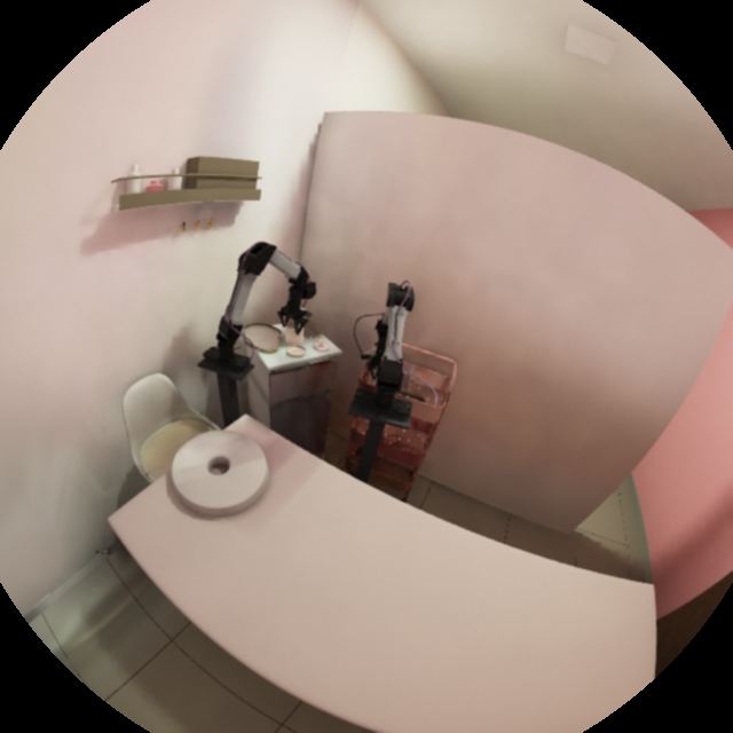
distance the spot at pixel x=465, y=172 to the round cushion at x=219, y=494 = 149.9 cm.
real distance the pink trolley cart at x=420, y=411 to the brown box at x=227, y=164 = 128.3 cm.
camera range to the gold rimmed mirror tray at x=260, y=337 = 129.2 cm.
